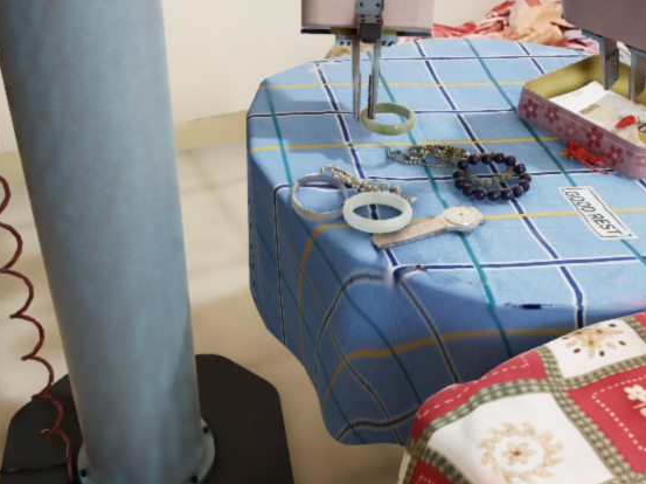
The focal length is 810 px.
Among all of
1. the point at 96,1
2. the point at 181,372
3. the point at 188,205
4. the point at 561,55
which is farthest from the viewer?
the point at 188,205

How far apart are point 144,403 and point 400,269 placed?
47.8cm

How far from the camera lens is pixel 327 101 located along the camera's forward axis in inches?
42.43

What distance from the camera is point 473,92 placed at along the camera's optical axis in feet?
3.647

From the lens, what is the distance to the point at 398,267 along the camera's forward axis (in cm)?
79.4

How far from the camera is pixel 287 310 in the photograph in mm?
1040

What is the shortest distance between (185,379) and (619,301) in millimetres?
615

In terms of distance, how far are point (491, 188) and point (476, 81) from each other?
28.6 centimetres

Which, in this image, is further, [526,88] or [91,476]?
[91,476]

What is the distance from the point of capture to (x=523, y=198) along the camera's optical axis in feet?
2.948

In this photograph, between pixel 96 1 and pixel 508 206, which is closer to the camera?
pixel 96 1

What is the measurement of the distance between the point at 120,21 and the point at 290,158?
9.93 inches

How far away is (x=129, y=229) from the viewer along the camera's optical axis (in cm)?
93.2

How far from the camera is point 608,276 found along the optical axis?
2.586 ft

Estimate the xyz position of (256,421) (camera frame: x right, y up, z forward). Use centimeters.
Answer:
(-11.1, -29.9, 135.0)

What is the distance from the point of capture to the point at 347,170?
936mm

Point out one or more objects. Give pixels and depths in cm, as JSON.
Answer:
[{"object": "pale jade bangle", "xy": [367, 198], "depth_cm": 87.3}, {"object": "pink metal tin box", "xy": [539, 104], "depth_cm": 101.9}, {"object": "dark purple bead bracelet", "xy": [456, 174], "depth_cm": 90.9}, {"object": "silver wristwatch", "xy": [462, 215], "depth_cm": 84.1}, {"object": "green jade bangle", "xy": [396, 110], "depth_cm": 95.2}]

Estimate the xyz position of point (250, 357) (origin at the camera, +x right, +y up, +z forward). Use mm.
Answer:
(-137, -219, 1537)
